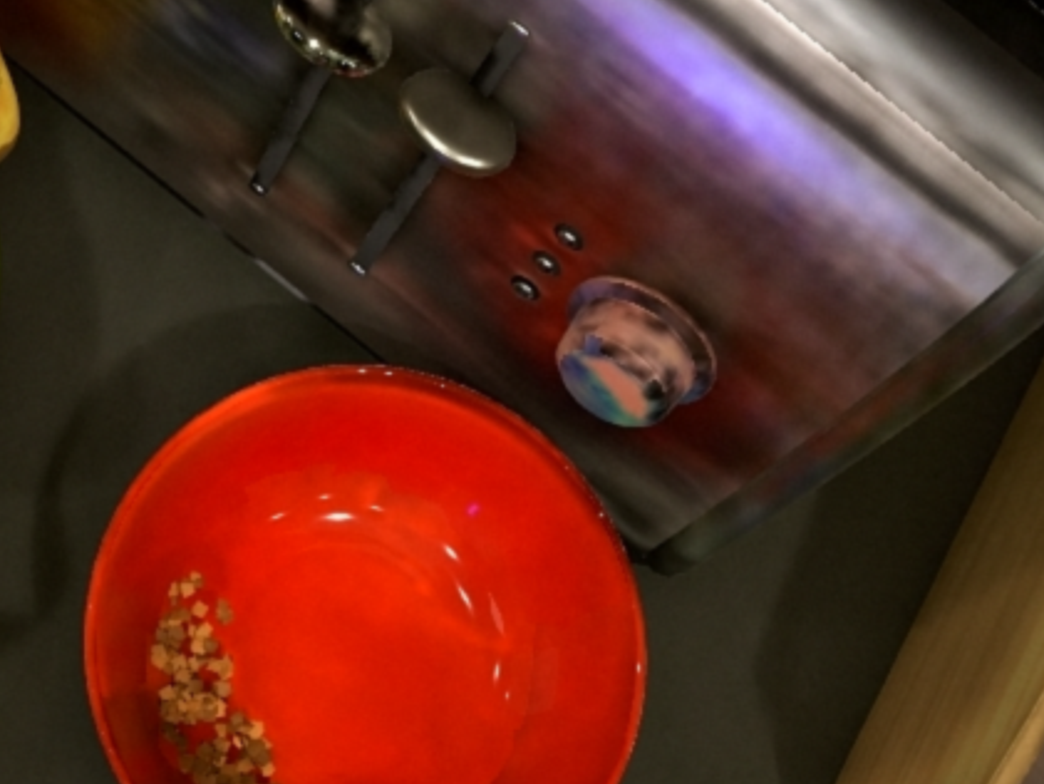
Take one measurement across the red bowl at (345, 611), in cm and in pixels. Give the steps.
Physical size ≈ 14.0 cm
Opposite edges: (84, 641), (644, 641)
Apparent size = 644 - 84 = 560 px
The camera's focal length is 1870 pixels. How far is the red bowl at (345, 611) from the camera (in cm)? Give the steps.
Depth = focal length × physical size / apparent size = 1870 × 14.0 / 560 = 46.8 cm
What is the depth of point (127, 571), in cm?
46.7
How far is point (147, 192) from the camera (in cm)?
54.3
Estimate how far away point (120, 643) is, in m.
0.465
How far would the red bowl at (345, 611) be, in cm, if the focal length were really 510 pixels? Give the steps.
Depth = focal length × physical size / apparent size = 510 × 14.0 / 560 = 12.8 cm
